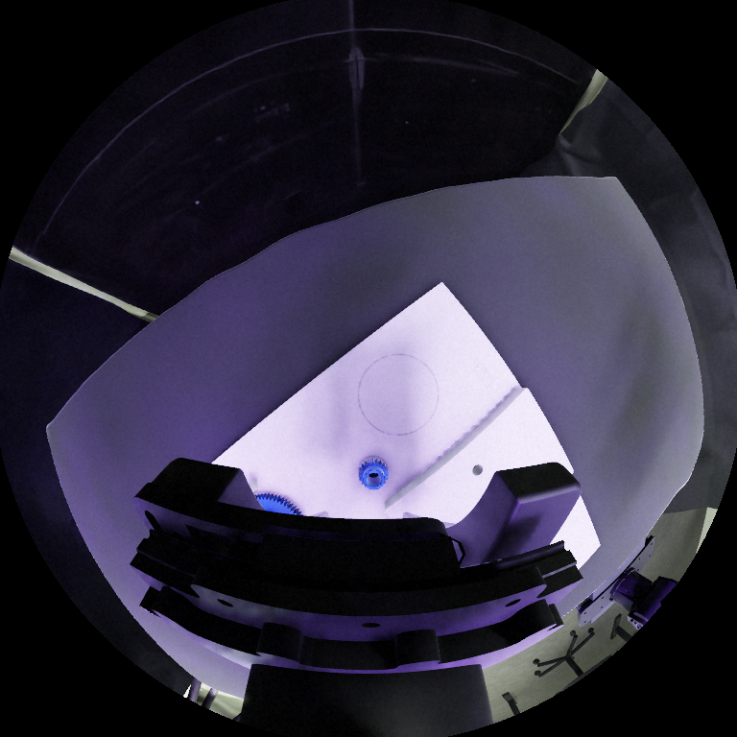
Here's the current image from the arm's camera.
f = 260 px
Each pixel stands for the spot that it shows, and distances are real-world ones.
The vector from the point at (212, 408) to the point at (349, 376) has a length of 5.0 inches.
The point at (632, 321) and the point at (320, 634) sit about 16.5 inches from each other.
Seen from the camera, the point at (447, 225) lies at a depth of 8.5 inches.
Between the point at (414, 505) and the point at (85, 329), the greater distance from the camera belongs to the point at (85, 329).
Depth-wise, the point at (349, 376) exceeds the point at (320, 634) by 6.8 inches.
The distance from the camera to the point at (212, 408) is 7.9 inches.
